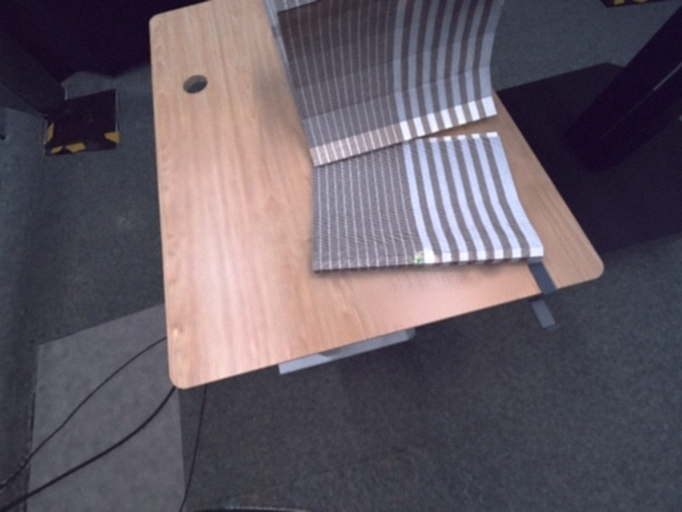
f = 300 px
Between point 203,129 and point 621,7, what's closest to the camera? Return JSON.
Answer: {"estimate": "point 203,129"}
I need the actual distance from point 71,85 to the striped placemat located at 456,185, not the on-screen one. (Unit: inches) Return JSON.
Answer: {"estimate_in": 80.3}
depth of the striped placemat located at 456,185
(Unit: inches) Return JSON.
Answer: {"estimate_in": 18.3}
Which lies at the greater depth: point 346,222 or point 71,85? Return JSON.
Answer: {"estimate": "point 71,85"}
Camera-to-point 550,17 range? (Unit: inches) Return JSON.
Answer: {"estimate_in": 59.0}
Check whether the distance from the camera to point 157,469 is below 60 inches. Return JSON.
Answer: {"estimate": true}
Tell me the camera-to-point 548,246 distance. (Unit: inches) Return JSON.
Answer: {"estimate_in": 17.1}
